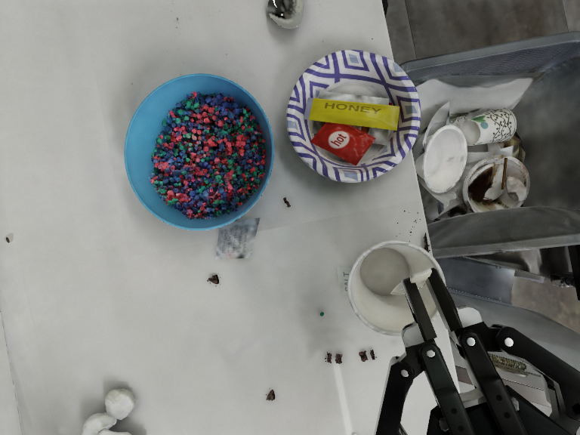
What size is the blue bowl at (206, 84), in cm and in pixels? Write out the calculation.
Actual size ≈ 17.7 cm
Opposite edges: (144, 206), (254, 97)
Size in pixels = √((254 - 144)² + (206 - 97)²) = 155 px
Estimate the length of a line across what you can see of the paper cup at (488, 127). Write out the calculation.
Actual size ≈ 7.1 cm
Opposite edges: (486, 112), (490, 142)
Size in pixels = √((490 - 486)² + (142 - 112)²) = 30 px
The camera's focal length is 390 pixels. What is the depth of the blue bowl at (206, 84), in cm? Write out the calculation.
Depth = focal length · actual size / size in pixels = 390 · 17.7 / 155 = 44.5 cm
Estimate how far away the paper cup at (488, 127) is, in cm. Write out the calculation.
Depth = focal length · actual size / size in pixels = 390 · 7.1 / 30 = 92.3 cm
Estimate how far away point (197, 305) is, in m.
0.508
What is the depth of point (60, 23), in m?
0.533
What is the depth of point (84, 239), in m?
0.530
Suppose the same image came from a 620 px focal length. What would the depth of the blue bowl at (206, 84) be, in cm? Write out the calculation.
Depth = focal length · actual size / size in pixels = 620 · 17.7 / 155 = 70.8 cm
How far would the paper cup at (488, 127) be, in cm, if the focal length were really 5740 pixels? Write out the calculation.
Depth = focal length · actual size / size in pixels = 5740 · 7.1 / 30 = 1358.5 cm
